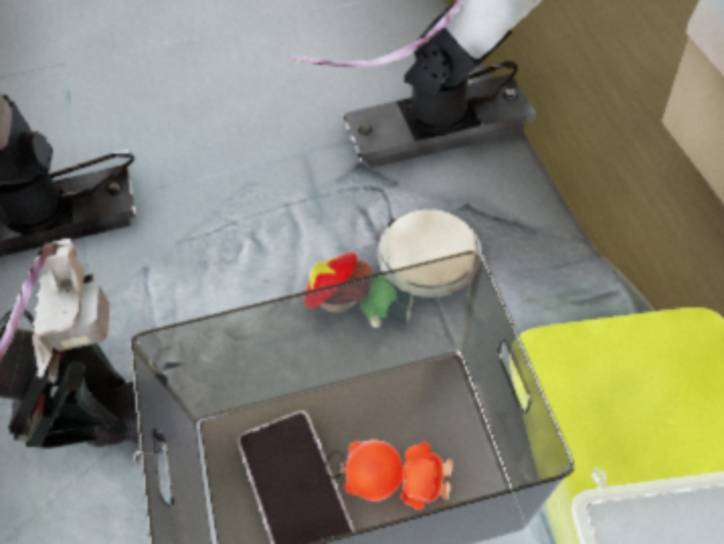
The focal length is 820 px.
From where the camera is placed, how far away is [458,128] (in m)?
0.927

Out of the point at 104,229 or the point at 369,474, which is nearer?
the point at 369,474

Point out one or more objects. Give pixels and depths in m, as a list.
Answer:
- grey clear storage box (439, 314): 0.724 m
- red figure keychain (371, 472): 0.659 m
- black phone (282, 478): 0.695 m

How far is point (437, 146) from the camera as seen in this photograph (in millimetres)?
939

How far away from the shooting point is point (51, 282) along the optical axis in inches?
23.46

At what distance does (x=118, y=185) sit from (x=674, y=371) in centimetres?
60.1

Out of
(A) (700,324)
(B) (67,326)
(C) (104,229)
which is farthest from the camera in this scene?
(C) (104,229)

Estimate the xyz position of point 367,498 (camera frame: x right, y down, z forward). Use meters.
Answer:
(0.004, 0.187, 0.670)

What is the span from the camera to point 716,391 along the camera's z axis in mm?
710

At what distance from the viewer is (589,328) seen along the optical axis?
0.757 metres

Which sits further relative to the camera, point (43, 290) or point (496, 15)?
point (496, 15)

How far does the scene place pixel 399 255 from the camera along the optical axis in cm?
80.5

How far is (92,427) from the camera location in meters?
0.690

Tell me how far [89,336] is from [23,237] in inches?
12.80

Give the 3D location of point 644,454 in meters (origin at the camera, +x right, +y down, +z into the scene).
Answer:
(0.234, 0.151, 0.677)

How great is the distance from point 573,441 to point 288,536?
251mm

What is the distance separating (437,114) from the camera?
2.978ft

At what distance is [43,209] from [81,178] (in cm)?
7.0
